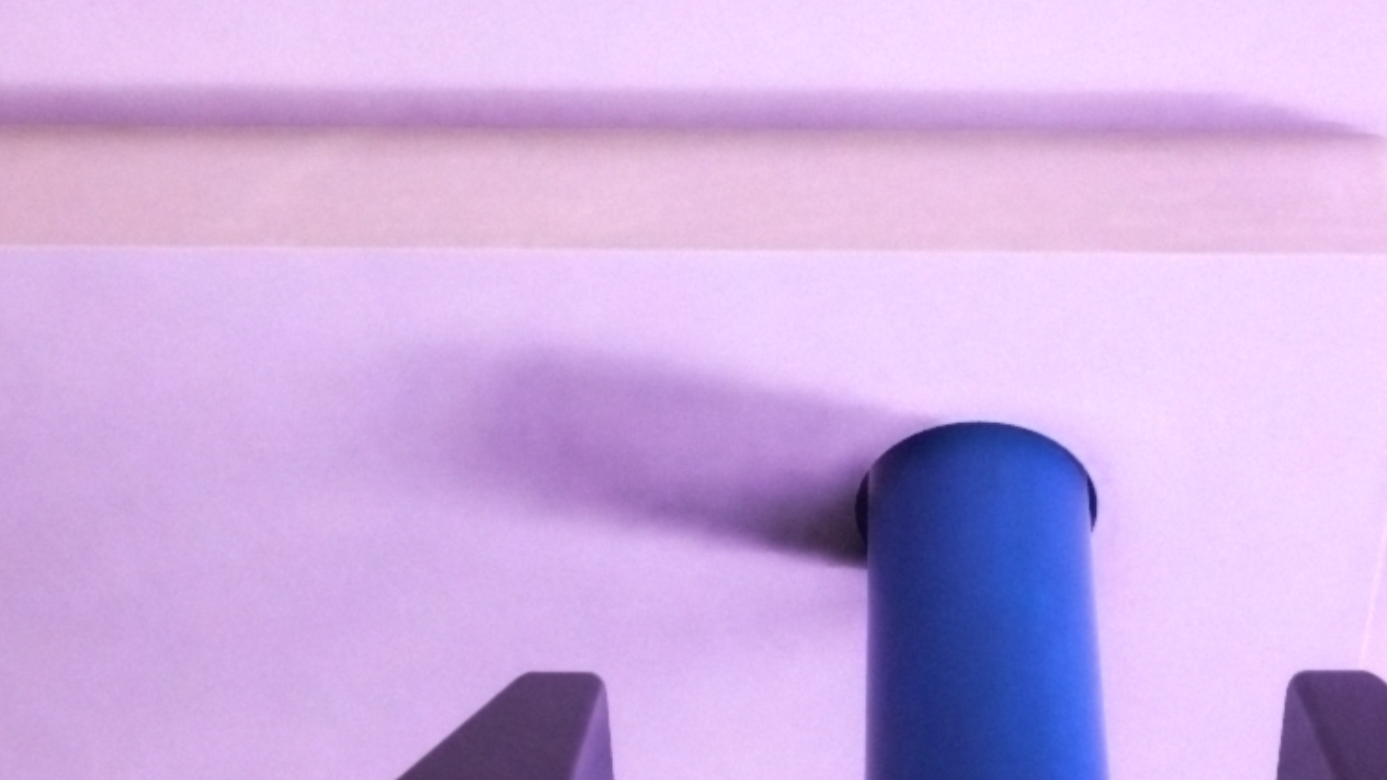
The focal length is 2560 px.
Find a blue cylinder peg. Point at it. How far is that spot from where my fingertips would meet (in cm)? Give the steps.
Where the fingertips would meet: at (946, 725), depth ≈ 12.5 cm
Blue cylinder peg: at (1017, 555), depth ≈ 17.0 cm
Ahead = object depth − fingertip depth = 17.0 − 12.5 = 4.5 cm
Right of the fingertips ≈ 0.6 cm
Down from the fingertips ≈ -0.5 cm
Total distance = √(ahead² + right² + down²) = √(4.5² + 0.6² + (-0.5)²) = 4.6 cm
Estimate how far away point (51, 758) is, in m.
0.20
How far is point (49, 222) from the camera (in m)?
0.17
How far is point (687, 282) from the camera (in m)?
0.17
